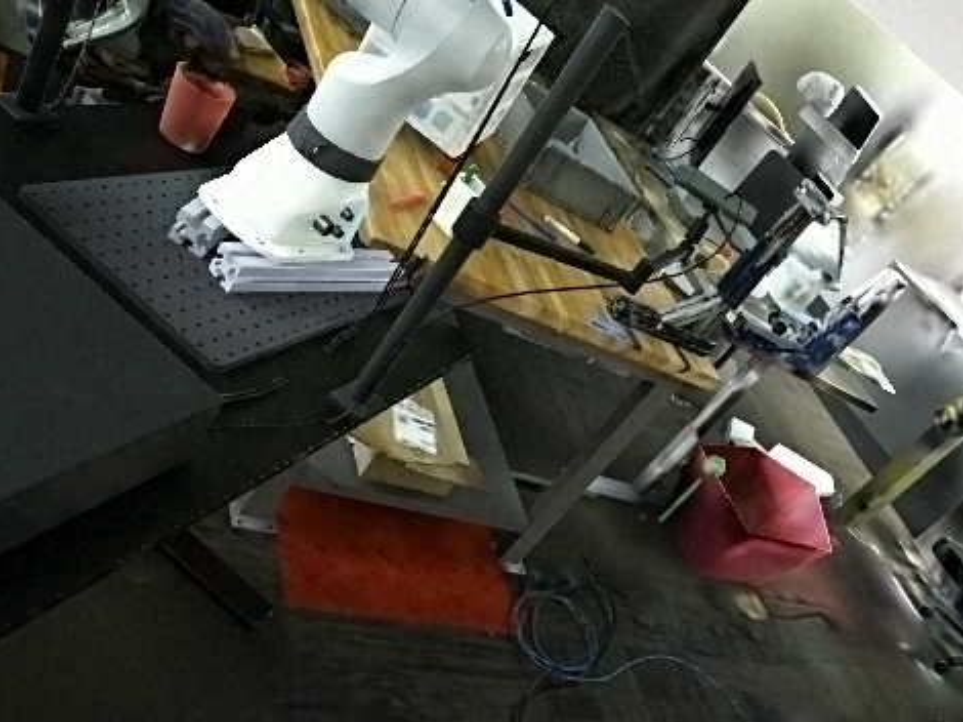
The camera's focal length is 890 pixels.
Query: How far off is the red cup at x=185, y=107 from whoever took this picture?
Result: I'd estimate 1.26 metres.
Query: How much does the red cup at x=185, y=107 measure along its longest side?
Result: It measures roughly 0.12 metres.
